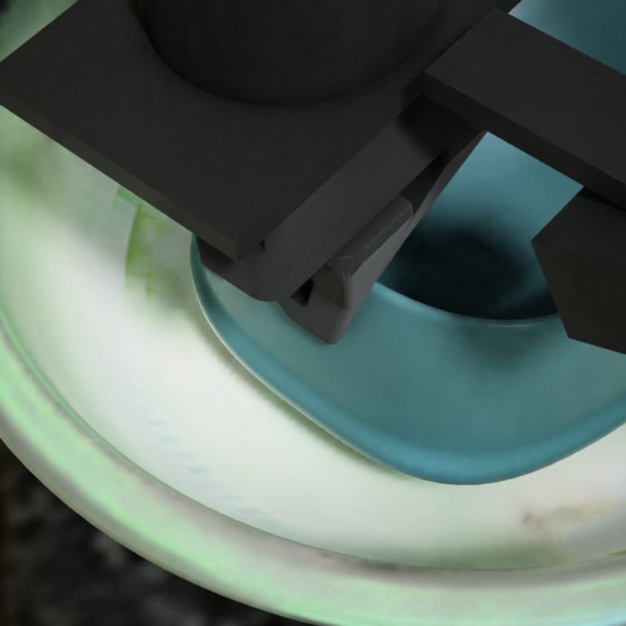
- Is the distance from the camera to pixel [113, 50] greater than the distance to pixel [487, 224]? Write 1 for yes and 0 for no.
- 0
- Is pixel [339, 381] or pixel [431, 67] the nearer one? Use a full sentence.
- Weighing pixel [339, 381] against pixel [431, 67] for camera distance, the nearer is pixel [431, 67].
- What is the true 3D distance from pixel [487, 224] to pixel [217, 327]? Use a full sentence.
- The direct distance between pixel [487, 224] and pixel [217, 327] works out to 0.081 m.
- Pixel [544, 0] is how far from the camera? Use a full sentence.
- From the viewpoint of this photo, pixel [544, 0] is 0.472 m away.
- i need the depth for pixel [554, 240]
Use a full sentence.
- The camera is separated from pixel [554, 240] by 0.286 m.
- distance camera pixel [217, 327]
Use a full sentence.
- The camera is separated from pixel [217, 327] by 0.454 m.
